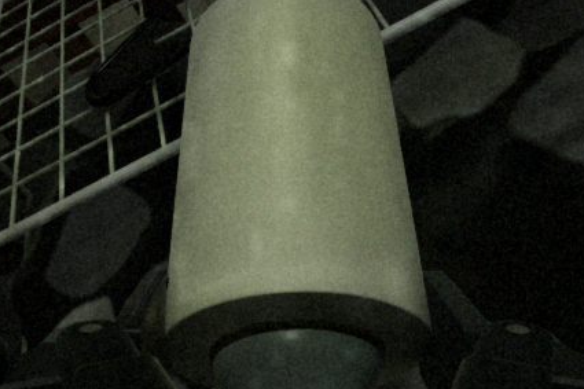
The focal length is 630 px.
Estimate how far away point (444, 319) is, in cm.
12.9
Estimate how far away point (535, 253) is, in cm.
34.5
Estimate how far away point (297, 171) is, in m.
0.137
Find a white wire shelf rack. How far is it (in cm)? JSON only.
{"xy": [26, 224], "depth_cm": 28.5}
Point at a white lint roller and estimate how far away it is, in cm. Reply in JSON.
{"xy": [267, 264], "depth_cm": 12.4}
